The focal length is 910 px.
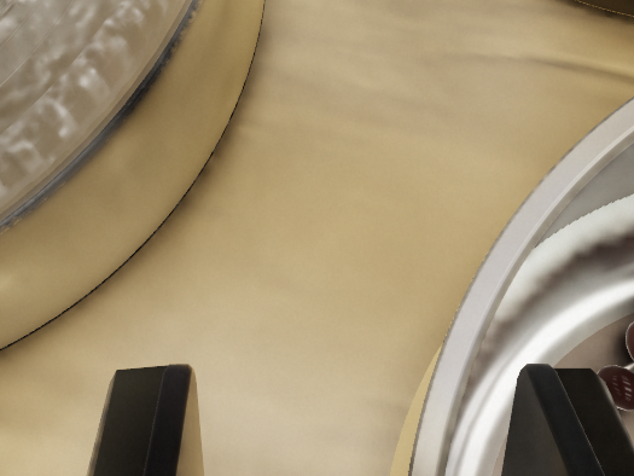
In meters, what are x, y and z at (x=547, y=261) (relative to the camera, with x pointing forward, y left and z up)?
(0.137, -0.035, -0.004)

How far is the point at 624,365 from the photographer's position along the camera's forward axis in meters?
0.140

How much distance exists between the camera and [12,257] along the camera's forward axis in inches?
4.64

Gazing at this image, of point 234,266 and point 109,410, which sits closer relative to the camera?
point 109,410

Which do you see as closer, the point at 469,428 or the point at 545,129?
the point at 469,428

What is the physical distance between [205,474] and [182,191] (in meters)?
0.046

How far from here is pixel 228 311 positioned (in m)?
0.147

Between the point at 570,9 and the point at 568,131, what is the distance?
0.023 m

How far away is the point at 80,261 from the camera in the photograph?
0.439ft

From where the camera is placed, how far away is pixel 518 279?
135mm

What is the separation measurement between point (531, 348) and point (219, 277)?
0.051 m

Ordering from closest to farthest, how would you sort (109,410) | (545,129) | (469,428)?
(109,410), (469,428), (545,129)

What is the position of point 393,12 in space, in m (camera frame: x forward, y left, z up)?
(0.163, -0.013, 0.040)

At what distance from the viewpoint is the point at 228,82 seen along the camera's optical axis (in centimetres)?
14.6

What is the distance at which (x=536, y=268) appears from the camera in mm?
137

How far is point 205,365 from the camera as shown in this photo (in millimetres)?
144

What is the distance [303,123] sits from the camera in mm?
156

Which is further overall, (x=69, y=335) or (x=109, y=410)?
(x=69, y=335)

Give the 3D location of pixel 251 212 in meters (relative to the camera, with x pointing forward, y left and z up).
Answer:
(0.152, 0.011, 0.004)

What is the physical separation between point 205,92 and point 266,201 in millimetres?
24

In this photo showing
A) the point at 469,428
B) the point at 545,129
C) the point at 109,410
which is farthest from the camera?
the point at 545,129

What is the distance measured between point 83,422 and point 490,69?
0.298ft

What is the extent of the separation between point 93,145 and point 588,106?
87 millimetres
